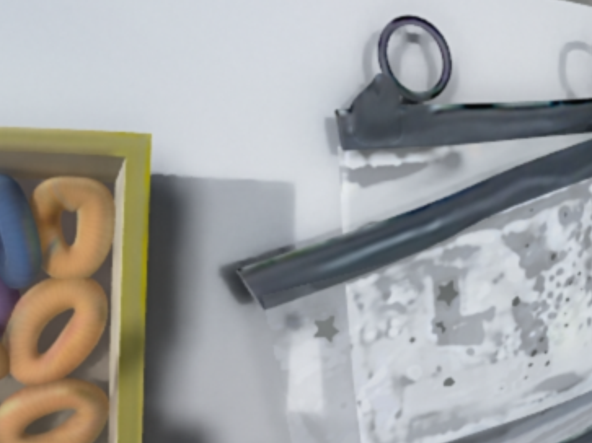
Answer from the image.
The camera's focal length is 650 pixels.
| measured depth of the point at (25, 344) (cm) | 12.5 |
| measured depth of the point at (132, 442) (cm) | 10.3 |
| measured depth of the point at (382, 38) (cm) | 16.4 |
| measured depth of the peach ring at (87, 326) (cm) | 13.0 |
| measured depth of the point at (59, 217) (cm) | 13.2 |
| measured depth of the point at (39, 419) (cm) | 13.3 |
